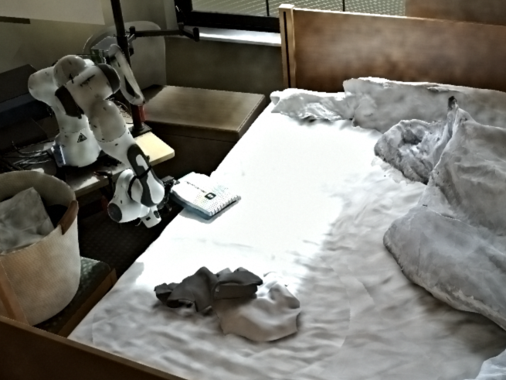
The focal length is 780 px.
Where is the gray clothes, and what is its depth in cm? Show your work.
Position in the image: (239, 284)
Opposite edges: (162, 301), (251, 272)
Size in the image = sqrt((251 - 162)^2 + (301 - 272)^2) = 94 px
True size: about 29.4 cm
Depth = focal length * true size / size in the image = 780 * 29.4 / 94 = 244.0 cm
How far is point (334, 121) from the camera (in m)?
3.246
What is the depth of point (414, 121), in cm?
297.3
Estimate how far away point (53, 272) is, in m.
2.356
